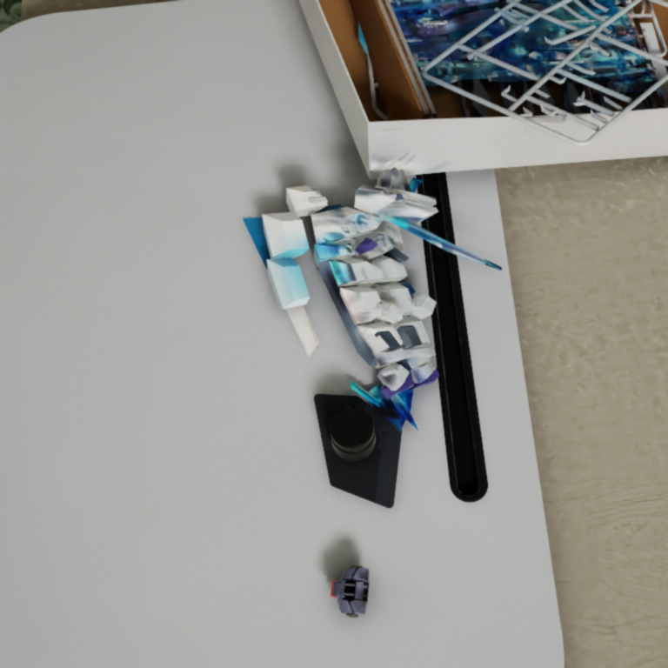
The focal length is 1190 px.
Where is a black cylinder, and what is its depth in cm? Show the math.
Position in the image: (360, 427)
Edges: (330, 435), (374, 431)
Size in pixels = sqrt((374 - 330)**2 + (435 - 431)**2) = 44 px
Physical size ~ 2.9 cm
Distance = focal length * physical size / size in pixels = 1190 * 2.9 / 44 = 78.4 cm
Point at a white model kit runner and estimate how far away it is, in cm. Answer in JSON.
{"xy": [545, 105], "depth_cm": 81.2}
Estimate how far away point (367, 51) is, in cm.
88.8
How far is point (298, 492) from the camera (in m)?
0.803
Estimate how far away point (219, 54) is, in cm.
94.1
